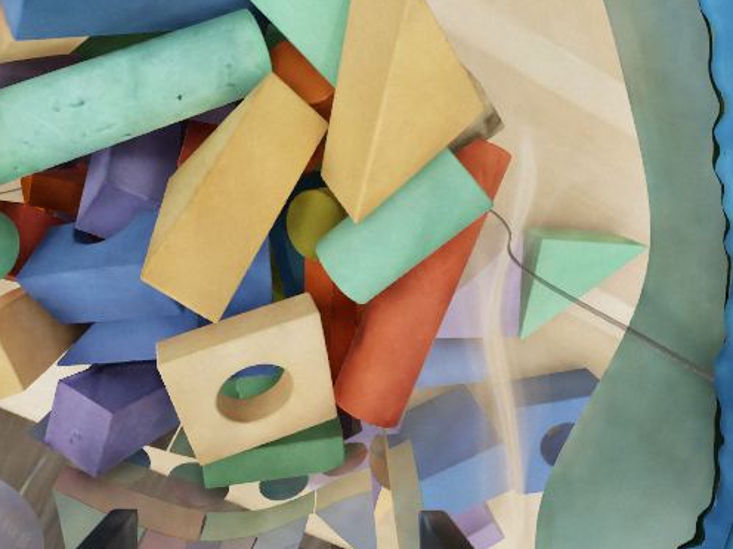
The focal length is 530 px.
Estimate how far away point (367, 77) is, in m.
0.20
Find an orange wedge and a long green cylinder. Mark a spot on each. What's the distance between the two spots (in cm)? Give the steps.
Orange wedge: at (377, 114), depth ≈ 20.2 cm
Long green cylinder: at (127, 102), depth ≈ 22.8 cm
Difference in the image plane ≈ 10.3 cm
Depth difference = 22.8 − 20.2 = 2.6 cm
Distance = √(difference in the image plane² + depth difference²) = √(10.3² + 2.6²) = 10.6 cm
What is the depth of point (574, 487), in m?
0.13
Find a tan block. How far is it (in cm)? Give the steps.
Position in the image: (297, 334)
Edges: (174, 405), (326, 353)
Size in pixels = √((326 − 174)² + (405 − 353)²) = 161 px
Physical size ≈ 7.3 cm
Depth = focal length × physical size / size in pixels = 530 × 7.3 / 161 = 24.0 cm
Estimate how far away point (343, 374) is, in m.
0.28
